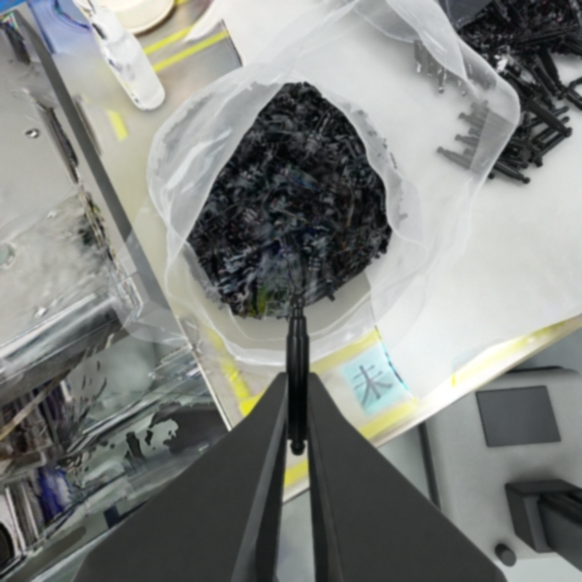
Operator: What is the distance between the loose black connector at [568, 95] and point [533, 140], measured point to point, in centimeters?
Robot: 6.7 centimeters.
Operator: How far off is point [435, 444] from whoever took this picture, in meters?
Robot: 0.915 meters.
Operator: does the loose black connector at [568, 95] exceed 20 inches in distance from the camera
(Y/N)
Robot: N.
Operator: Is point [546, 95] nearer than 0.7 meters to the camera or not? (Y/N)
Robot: Y.
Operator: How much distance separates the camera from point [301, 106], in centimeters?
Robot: 24.8 centimeters.
